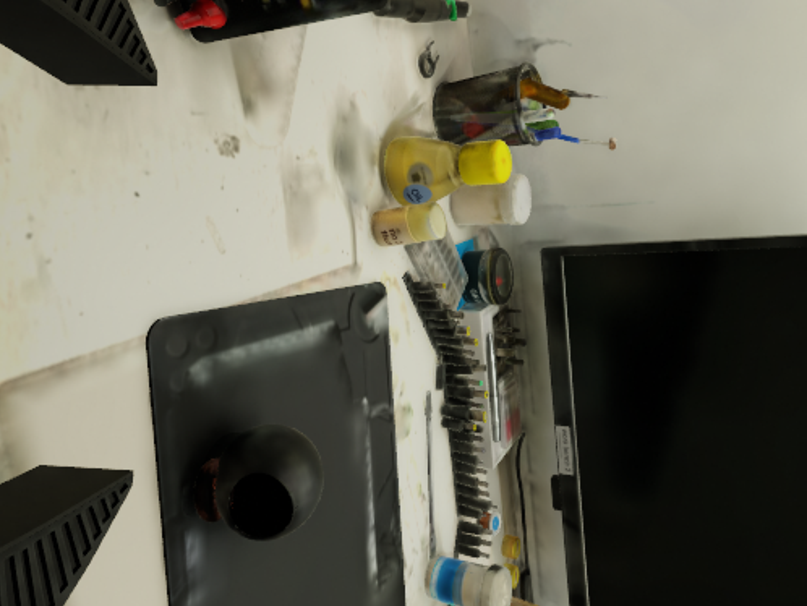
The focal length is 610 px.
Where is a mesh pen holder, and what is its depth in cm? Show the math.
Position in the image: (490, 96)
Endpoints: (523, 145), (526, 61)
Size in pixels = √((526 − 523)² + (145 − 61)²) = 84 px
True size ≈ 8.7 cm
Depth = focal length × true size / size in pixels = 610 × 8.7 / 84 = 63.2 cm
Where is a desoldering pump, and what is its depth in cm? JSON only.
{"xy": [409, 5], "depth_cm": 59.4}
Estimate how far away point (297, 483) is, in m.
0.373
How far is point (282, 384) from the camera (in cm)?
46.3
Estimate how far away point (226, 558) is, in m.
0.412
